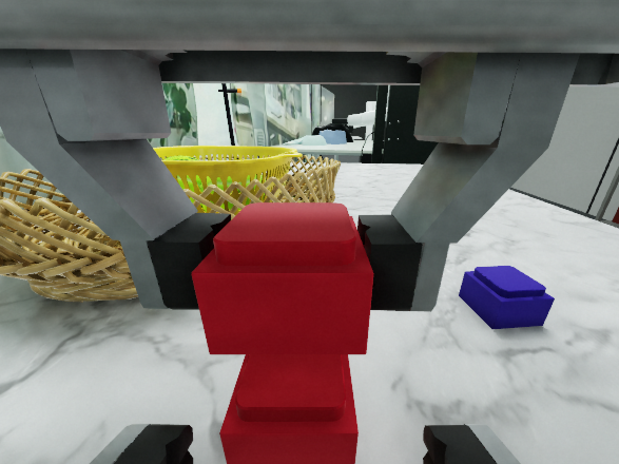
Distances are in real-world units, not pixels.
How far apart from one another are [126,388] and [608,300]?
28.3 centimetres

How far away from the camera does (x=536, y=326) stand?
0.449 feet

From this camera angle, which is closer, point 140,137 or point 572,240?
point 140,137

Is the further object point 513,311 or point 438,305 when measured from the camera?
point 438,305

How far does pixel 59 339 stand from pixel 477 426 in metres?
0.19

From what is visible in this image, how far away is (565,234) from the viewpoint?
0.853ft

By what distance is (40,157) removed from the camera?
0.135 feet

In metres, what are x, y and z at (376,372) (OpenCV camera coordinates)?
(0.032, 0.065, 0.113)

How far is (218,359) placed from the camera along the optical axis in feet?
0.40

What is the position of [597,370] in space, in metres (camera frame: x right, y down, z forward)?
(0.135, 0.065, 0.110)

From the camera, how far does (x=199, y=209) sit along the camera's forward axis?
7.42 inches

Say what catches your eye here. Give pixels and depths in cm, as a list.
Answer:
- blue block (519, 302): 12.9 cm
- red block (275, 251): 4.5 cm

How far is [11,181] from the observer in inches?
8.07

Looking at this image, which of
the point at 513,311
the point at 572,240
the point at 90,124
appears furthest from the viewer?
the point at 572,240

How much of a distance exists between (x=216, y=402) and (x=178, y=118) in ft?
3.14

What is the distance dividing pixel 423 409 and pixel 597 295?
16.7 cm

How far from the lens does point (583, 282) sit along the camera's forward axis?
177mm

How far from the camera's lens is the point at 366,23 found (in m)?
0.03
